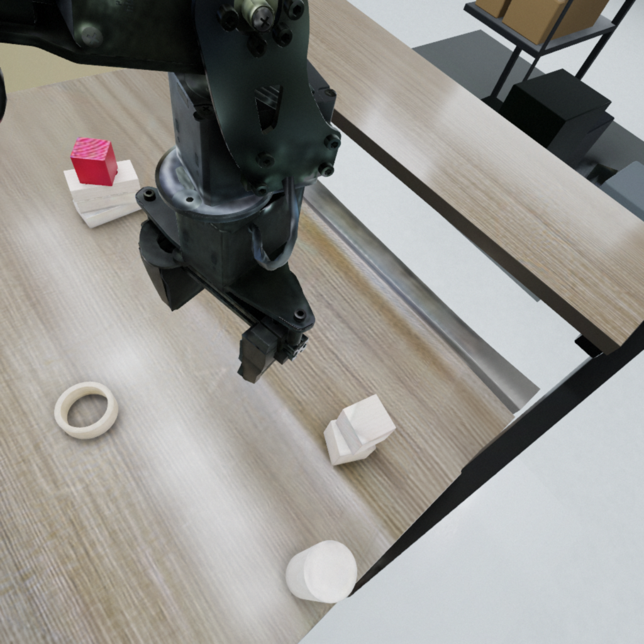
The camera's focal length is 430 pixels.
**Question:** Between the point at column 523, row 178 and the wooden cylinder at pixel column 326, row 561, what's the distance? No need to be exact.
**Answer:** about 0.34 m

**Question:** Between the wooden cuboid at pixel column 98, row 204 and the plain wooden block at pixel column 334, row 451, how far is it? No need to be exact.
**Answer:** about 0.33 m

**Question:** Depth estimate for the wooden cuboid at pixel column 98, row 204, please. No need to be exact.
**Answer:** about 0.42 m

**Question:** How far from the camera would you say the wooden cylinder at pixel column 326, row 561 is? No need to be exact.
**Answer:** about 0.23 m

